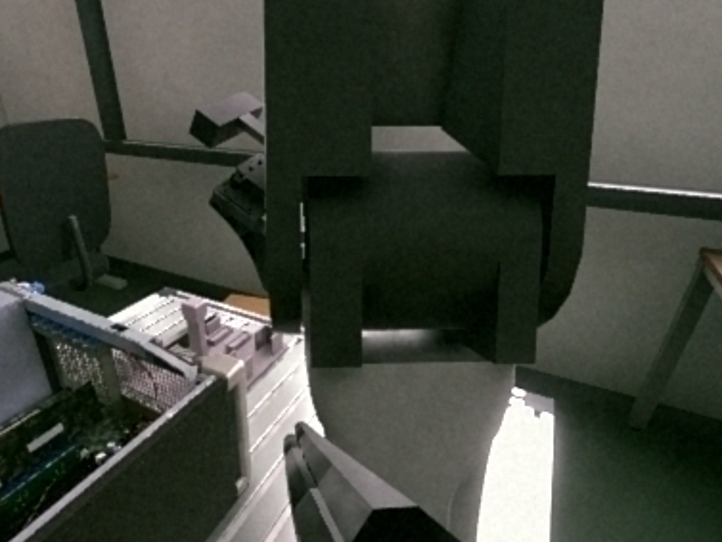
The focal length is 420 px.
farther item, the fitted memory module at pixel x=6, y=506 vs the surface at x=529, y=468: The surface at x=529, y=468
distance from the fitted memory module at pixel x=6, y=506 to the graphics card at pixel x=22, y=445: 62 mm
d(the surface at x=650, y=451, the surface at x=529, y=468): 1468 mm
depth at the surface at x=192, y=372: 409 mm
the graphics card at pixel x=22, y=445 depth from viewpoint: 400 mm
